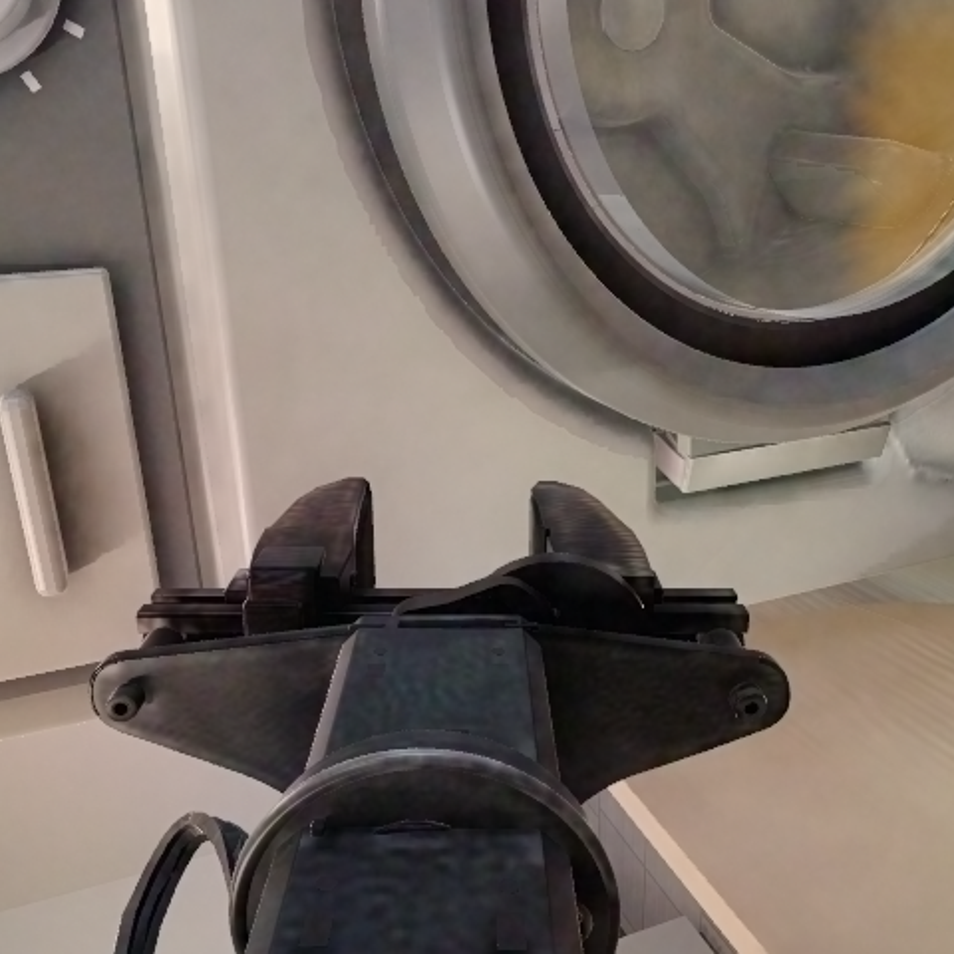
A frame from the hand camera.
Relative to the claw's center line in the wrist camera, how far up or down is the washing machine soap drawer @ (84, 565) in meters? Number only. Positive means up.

-0.020

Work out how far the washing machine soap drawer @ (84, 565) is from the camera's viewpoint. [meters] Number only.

0.236

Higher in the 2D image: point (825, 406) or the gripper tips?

point (825, 406)

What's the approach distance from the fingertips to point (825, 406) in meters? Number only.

0.069

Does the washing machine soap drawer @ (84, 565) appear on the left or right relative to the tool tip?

left

